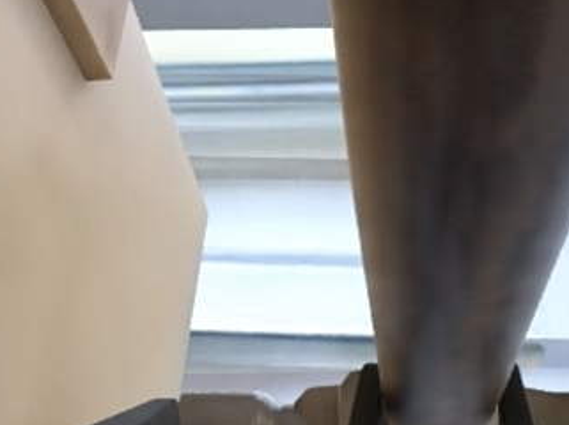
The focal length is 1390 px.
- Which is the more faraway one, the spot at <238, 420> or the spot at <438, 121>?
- the spot at <238, 420>
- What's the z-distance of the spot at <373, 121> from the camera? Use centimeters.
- approx. 13.8 cm
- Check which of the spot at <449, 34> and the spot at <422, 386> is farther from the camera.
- the spot at <422, 386>
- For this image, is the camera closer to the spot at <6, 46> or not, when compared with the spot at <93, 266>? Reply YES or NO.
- YES
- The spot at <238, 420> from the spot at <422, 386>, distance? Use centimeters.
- approx. 9.2 cm
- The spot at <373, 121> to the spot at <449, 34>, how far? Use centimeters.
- approx. 2.5 cm
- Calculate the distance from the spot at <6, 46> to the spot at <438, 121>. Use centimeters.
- approx. 68.0 cm
